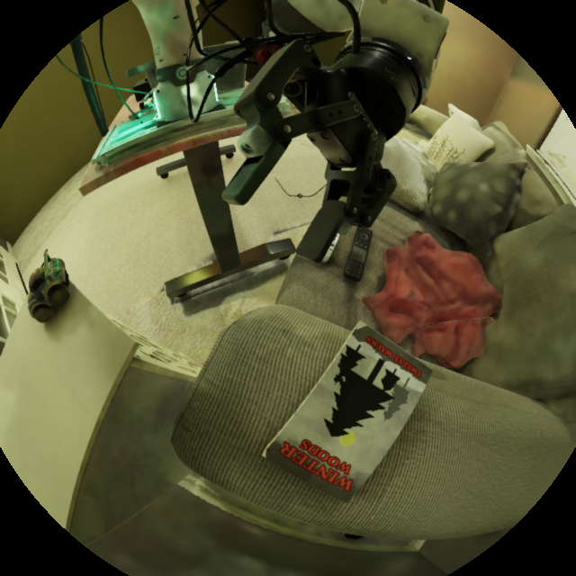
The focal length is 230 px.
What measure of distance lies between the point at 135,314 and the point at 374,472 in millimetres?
1142

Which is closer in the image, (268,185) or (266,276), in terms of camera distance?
(266,276)

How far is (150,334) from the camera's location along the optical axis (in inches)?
35.57

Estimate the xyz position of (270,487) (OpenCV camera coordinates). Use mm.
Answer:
(-20, 222, 183)

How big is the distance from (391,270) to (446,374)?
0.369 meters

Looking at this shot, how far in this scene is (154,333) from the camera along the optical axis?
2.977ft

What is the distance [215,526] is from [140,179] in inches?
86.28

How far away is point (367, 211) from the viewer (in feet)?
0.501

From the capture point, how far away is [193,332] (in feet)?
3.037

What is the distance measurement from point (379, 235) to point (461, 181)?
0.483 meters

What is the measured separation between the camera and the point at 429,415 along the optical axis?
20.7 cm

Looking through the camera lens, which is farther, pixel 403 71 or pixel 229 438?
pixel 229 438

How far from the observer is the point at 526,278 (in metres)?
0.341

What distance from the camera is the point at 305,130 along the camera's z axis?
0.325 feet

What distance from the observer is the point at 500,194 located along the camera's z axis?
49.9 cm

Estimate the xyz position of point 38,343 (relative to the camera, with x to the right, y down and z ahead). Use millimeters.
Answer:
(-325, 72, 157)

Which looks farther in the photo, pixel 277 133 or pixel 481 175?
pixel 481 175
